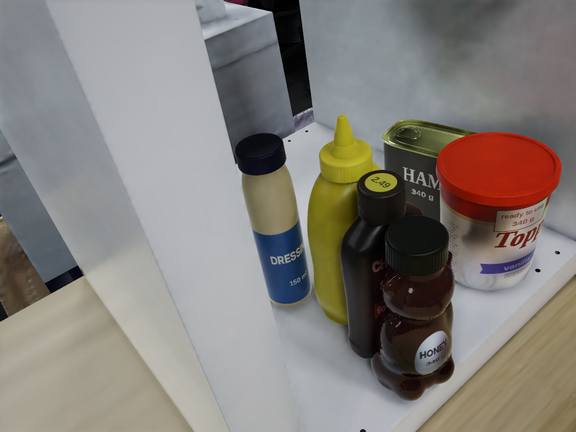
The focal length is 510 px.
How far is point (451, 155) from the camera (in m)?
0.43
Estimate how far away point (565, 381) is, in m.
0.42
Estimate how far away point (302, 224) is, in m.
0.56
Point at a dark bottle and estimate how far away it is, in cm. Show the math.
Position in the image: (411, 355)
Endpoints: (379, 325), (452, 326)
Span in pixels = √((452 - 379)² + (326 - 325)²) = 73 px
Real span ≈ 5.3 cm
Depth = focal length × real span / span in pixels = 510 × 5.3 / 73 = 37.0 cm
